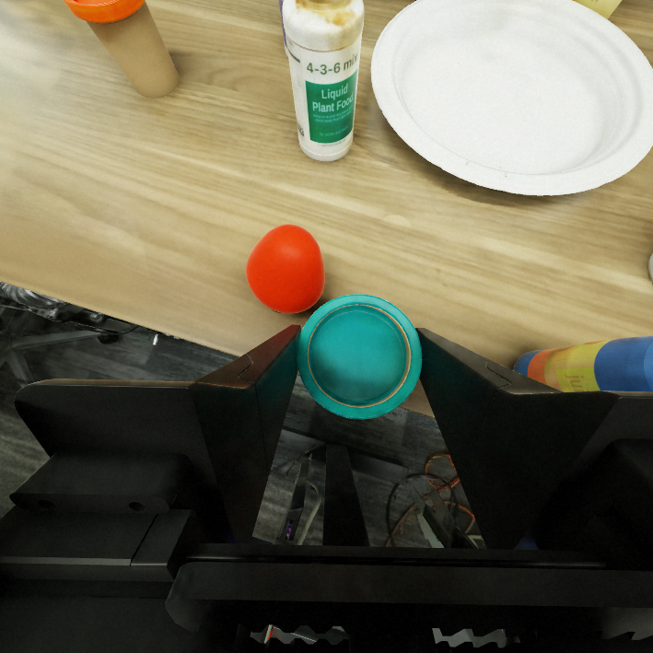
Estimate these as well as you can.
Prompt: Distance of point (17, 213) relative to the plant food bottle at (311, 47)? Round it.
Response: ~0.23 m

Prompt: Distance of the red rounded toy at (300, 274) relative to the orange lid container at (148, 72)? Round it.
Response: ~0.22 m

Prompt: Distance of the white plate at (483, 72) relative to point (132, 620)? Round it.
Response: ~0.35 m

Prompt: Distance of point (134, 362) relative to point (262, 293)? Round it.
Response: ~1.43 m

